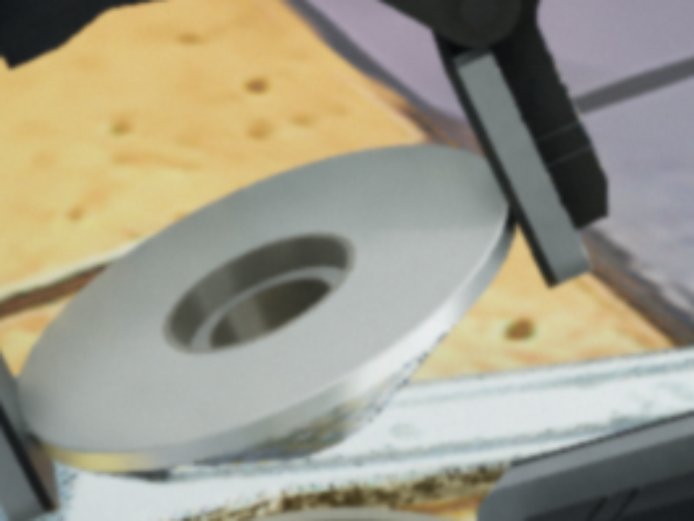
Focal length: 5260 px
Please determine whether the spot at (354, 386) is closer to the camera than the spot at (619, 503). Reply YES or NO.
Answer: NO
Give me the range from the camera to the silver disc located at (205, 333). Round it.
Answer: 74 centimetres
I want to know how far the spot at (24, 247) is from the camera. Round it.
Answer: 94 centimetres
